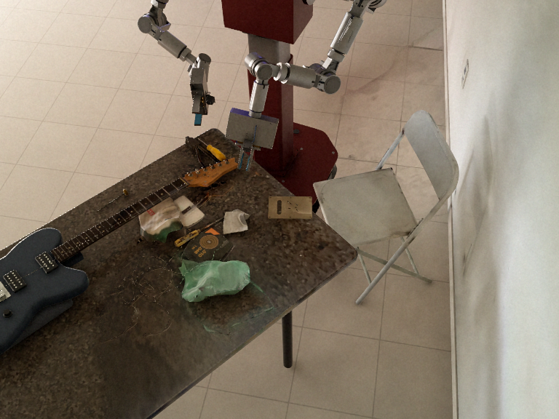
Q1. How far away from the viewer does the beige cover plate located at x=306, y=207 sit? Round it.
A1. It's roughly 1.9m from the lens.

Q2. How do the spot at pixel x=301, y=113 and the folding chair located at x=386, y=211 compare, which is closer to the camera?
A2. The folding chair located at x=386, y=211 is closer to the camera.

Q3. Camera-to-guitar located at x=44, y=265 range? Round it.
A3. I'd estimate 1.7m.

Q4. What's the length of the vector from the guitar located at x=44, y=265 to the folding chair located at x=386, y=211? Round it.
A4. Around 1.3m.

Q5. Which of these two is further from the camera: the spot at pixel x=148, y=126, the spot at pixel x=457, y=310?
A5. Probably the spot at pixel x=148, y=126.

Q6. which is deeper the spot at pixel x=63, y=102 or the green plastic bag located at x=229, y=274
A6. The spot at pixel x=63, y=102 is deeper.

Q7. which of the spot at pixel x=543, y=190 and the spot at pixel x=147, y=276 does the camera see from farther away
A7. That's the spot at pixel x=147, y=276.

